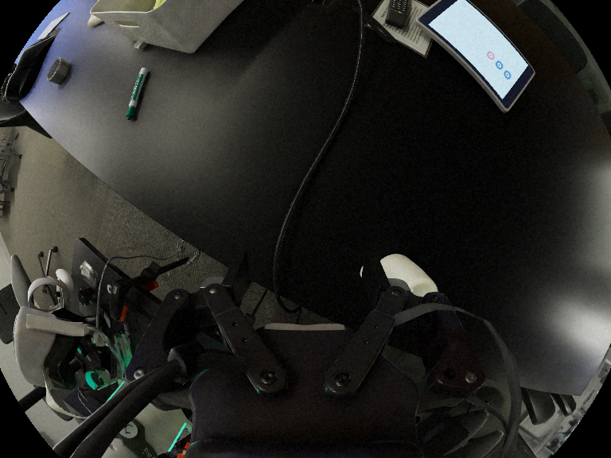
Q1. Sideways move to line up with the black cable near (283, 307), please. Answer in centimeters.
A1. Left: 3.8 cm.

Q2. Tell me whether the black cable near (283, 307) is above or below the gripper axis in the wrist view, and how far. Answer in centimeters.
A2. Down: 20.1 cm.

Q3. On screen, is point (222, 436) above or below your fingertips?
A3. Below.

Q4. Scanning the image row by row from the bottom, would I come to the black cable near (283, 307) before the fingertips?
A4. Yes.

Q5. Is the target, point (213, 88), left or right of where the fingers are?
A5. Left.

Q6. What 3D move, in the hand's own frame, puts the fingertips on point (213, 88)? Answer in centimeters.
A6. Left: 16.9 cm, up: 16.7 cm, forward: 28.7 cm.

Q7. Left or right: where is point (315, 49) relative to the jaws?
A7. Right.

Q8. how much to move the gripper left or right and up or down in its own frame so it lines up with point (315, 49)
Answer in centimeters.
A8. Right: 1.8 cm, up: 23.8 cm.

